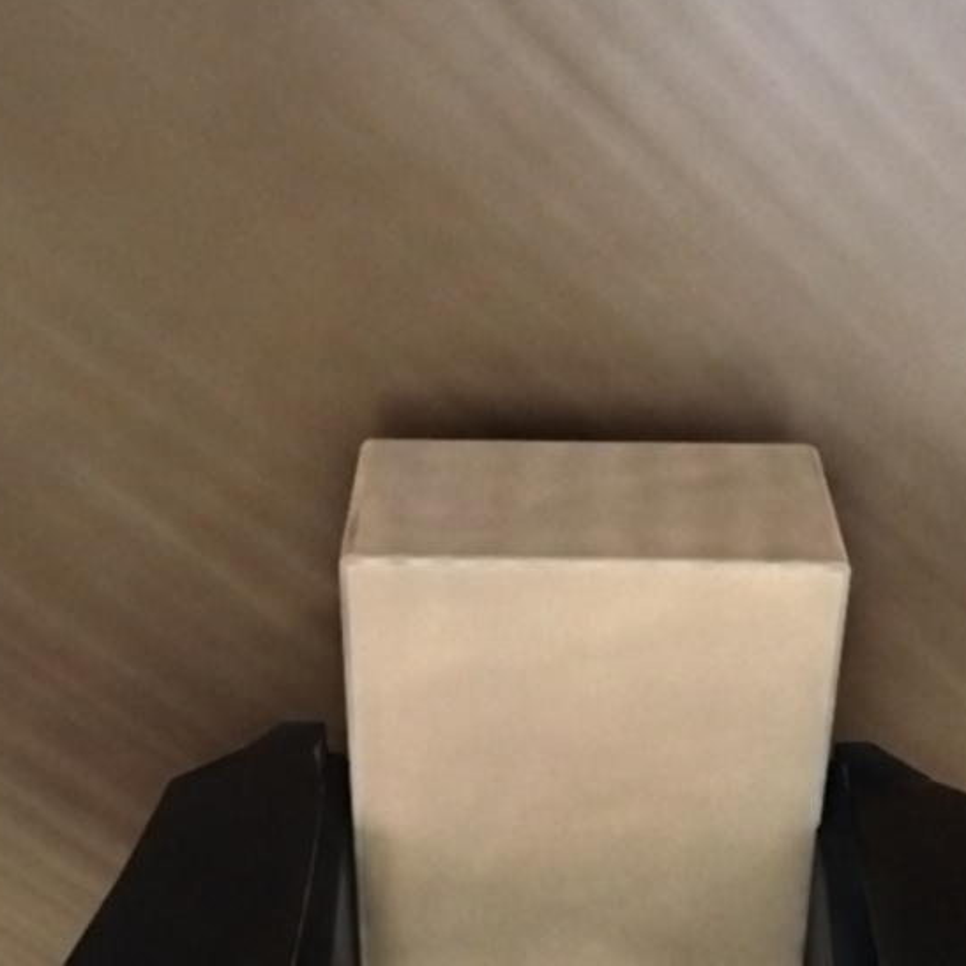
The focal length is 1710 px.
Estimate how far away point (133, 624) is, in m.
0.127
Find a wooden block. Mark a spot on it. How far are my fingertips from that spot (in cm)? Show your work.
Where the fingertips would meet: at (581, 851), depth ≈ 12.1 cm
Wooden block: at (530, 765), depth ≈ 10.6 cm
Forward = object depth - fingertip depth = 10.6 - 12.1 = -1.5 cm
Right of the fingertips ≈ -0.3 cm
Down from the fingertips ≈ -0.9 cm
Straight-line distance = √(forward² + right² + down²) = √((-1.5)² + (-0.3)² + (-0.9)²) = 1.8 cm
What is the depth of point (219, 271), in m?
0.113
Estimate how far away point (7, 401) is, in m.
0.118
